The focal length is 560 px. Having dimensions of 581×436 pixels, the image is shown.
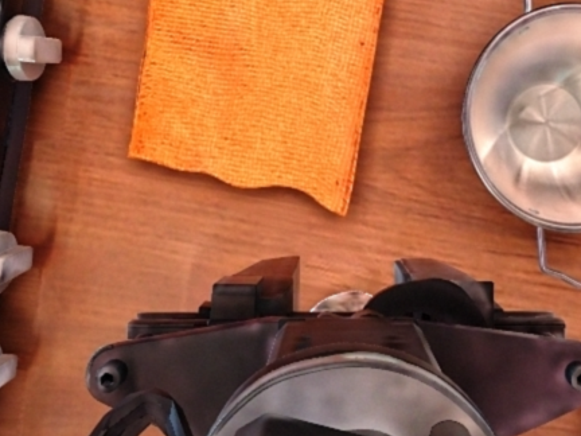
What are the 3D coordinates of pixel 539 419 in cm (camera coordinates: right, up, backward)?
(4.9, -3.9, -10.9)

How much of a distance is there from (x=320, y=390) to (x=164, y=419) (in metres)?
0.04

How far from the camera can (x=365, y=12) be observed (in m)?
0.25

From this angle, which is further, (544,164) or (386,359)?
(544,164)

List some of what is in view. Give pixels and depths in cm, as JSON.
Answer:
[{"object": "silver pan", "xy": [572, 102], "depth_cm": 26.0}, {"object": "orange cloth", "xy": [241, 57], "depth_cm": 25.5}]

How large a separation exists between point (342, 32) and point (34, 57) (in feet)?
0.42

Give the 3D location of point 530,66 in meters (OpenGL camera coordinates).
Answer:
(0.115, 0.072, -0.256)

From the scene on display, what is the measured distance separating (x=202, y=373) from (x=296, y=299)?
0.05 metres

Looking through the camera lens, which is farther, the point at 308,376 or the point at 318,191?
the point at 318,191

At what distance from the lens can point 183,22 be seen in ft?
0.83

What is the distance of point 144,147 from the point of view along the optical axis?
0.852ft

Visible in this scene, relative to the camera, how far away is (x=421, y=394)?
6.6 cm

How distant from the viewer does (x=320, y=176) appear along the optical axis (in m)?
0.26

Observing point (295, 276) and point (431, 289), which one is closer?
point (431, 289)

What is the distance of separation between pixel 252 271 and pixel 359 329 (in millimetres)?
55

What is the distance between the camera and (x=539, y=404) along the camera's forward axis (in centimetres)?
10.9

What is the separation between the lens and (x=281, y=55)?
0.834 feet

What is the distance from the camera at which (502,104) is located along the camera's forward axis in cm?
25.9
